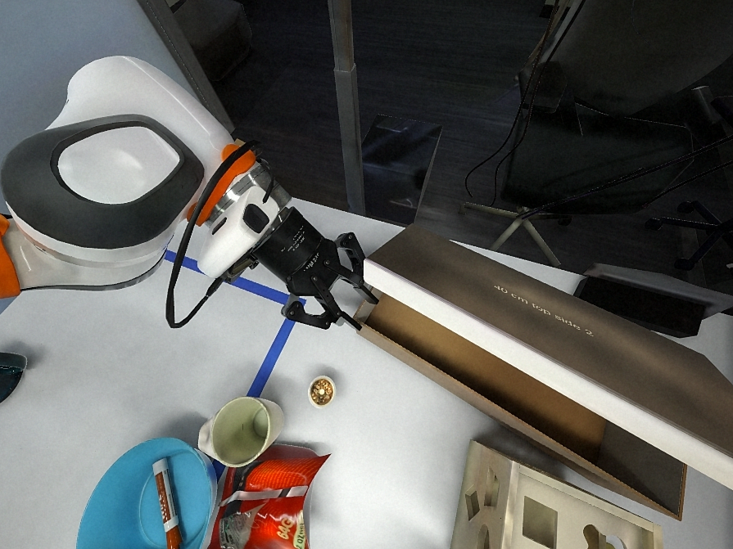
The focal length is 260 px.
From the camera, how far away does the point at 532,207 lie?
891 mm

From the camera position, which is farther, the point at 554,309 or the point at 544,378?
the point at 554,309

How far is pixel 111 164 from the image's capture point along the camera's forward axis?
0.519 ft

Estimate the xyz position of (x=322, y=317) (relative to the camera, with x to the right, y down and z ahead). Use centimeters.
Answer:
(-5.7, 5.2, 32.1)

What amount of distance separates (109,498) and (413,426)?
18.06 inches

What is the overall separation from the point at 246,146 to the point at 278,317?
1.224 ft

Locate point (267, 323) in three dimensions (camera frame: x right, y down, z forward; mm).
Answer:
(-202, 96, 515)

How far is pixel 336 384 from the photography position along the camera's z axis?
47.0 centimetres

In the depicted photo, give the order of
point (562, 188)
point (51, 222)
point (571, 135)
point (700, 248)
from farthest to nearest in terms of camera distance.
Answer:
point (700, 248), point (571, 135), point (562, 188), point (51, 222)

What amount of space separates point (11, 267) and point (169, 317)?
120 mm

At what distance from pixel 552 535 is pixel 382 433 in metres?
0.254

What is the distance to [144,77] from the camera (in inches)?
7.62

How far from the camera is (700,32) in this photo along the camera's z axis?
30.85 inches

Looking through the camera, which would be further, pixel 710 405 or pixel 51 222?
pixel 710 405

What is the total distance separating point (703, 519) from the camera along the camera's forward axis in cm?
39.9

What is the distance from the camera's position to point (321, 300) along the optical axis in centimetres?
32.9

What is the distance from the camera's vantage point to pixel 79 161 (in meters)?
0.148
